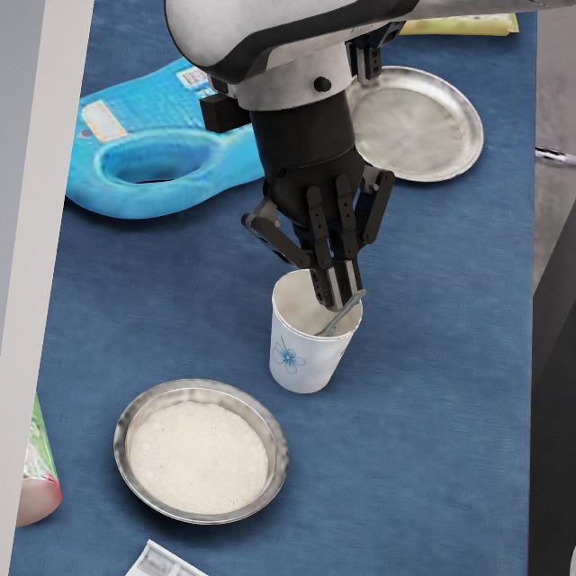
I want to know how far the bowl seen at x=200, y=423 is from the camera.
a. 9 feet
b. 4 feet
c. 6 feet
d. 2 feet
c
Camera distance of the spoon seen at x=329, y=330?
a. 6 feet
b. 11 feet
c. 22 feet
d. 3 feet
a
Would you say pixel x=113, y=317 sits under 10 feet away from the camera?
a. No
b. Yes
b
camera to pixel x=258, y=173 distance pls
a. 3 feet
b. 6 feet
b
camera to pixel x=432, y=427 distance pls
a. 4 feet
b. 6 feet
b
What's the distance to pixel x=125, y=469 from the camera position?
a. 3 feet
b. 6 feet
b
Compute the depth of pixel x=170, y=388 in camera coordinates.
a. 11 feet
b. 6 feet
b
